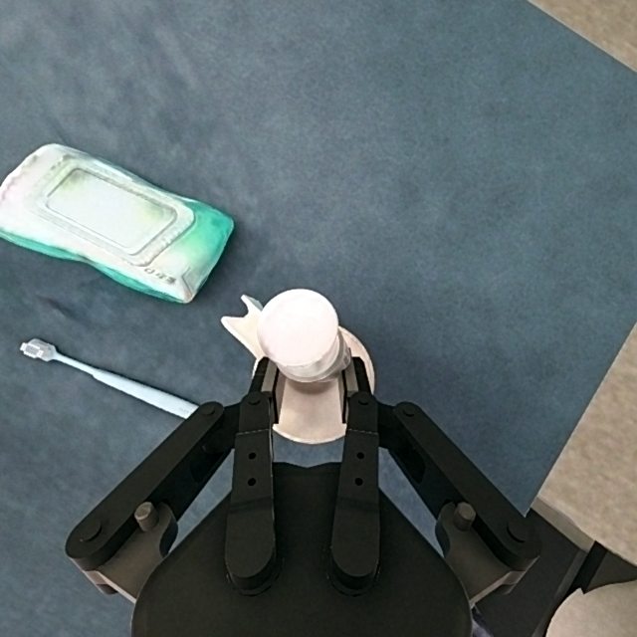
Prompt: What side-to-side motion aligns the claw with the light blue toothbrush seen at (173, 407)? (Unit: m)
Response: 0.134 metres left.

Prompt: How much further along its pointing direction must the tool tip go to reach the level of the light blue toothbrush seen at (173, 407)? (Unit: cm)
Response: 6.8 centimetres.

